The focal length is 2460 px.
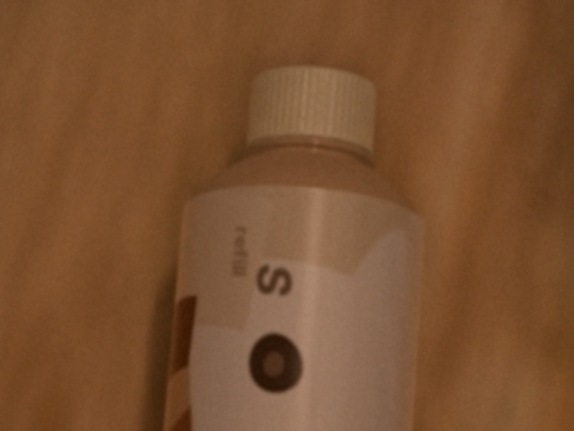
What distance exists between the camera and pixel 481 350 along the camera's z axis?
71.8 centimetres

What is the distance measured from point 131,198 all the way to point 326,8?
0.273 ft

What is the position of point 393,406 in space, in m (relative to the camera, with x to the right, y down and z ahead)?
(0.029, 0.051, 0.658)

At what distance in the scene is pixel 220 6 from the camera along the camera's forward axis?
73.9 centimetres

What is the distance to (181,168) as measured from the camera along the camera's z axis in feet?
2.383

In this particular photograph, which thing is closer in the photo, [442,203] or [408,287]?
[408,287]

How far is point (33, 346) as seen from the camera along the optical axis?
0.711m

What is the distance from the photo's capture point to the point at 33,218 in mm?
720

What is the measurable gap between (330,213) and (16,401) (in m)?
0.116

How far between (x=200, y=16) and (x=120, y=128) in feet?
0.139

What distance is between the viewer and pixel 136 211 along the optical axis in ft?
2.370

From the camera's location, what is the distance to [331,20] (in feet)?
2.429

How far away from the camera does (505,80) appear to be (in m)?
0.739

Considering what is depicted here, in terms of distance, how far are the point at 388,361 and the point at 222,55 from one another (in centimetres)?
12.6

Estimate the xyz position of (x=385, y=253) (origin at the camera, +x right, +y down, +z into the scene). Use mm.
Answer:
(27, 10, 662)

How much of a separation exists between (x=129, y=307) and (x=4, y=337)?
37 millimetres

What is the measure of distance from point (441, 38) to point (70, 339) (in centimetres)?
14.4

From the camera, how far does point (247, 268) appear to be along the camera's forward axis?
0.655m

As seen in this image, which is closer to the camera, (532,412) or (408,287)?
(408,287)

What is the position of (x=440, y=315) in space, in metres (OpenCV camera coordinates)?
(0.045, 0.029, 0.720)
